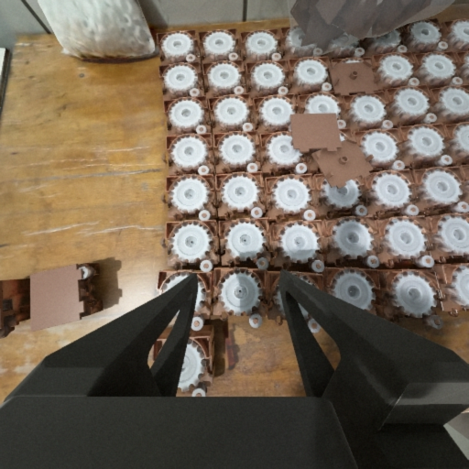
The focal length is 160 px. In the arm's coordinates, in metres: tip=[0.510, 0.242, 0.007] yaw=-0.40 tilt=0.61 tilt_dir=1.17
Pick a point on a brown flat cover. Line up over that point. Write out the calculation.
Brown flat cover: at (339, 172)
Spot straight below the gripper: (237, 273)
Gap right in the image ≈ 0.121 m
Gap up in the image ≈ 0.116 m
Image right, in the arm's axes = (cos(yaw), sin(yaw)) = (cos(-0.40), sin(-0.40)) = (0.921, -0.389)
Image up, in the arm's axes = (-sin(yaw), cos(yaw)) = (0.389, 0.921)
Move = gap right * image right + gap up * image up = 0.121 * (0.921, -0.389) + 0.116 * (0.389, 0.921) = (0.157, 0.060) m
Goal = tip + move = (0.510, 0.242) + (0.157, 0.060) = (0.667, 0.302) m
Length of the move = sqrt(0.157^2 + 0.060^2) = 0.168 m
Lined up to begin with (within 0.02 m)? 0.168 >= 0.02, so no
